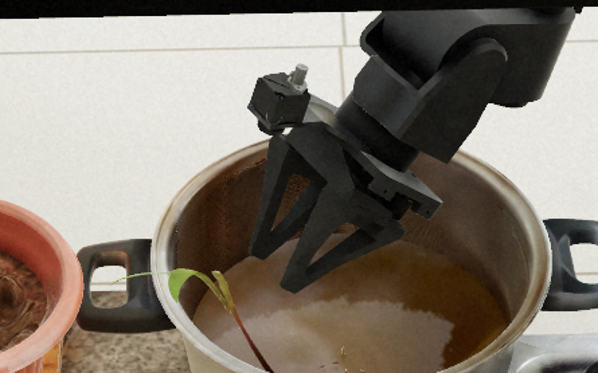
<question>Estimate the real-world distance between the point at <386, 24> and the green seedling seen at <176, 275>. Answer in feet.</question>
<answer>About 0.7 ft</answer>
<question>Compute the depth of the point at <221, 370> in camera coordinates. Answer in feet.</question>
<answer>About 6.5 ft</answer>
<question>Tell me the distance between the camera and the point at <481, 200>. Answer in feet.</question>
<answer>About 6.8 ft</answer>
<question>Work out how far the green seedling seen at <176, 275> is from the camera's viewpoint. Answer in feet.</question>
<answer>About 6.2 ft</answer>
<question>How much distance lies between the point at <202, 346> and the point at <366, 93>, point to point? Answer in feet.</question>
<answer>About 0.6 ft</answer>
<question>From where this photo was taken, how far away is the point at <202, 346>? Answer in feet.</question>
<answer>About 6.4 ft</answer>
